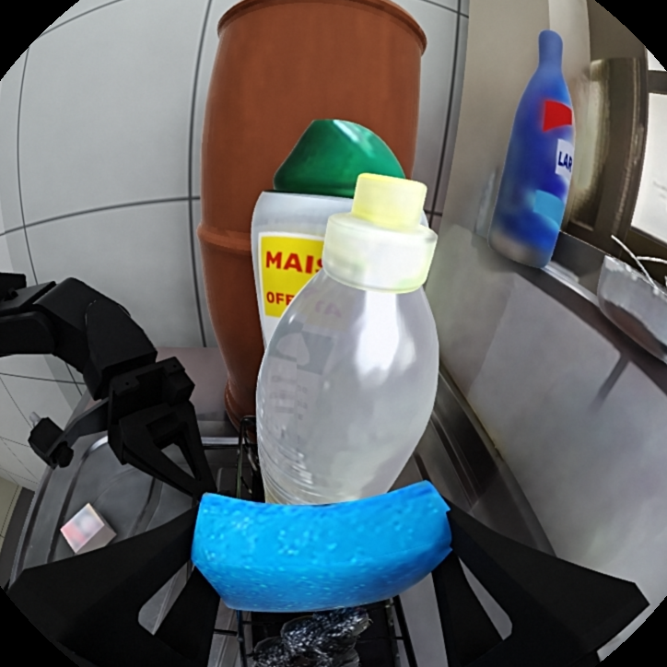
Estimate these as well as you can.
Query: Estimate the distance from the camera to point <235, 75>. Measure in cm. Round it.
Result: 12 cm
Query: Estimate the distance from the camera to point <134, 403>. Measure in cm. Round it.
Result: 19 cm
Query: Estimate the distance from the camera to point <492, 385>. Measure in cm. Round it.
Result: 28 cm
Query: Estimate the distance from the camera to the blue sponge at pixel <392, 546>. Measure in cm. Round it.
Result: 6 cm
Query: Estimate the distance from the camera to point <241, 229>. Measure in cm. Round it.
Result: 18 cm
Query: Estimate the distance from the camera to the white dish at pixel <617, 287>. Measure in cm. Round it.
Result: 12 cm
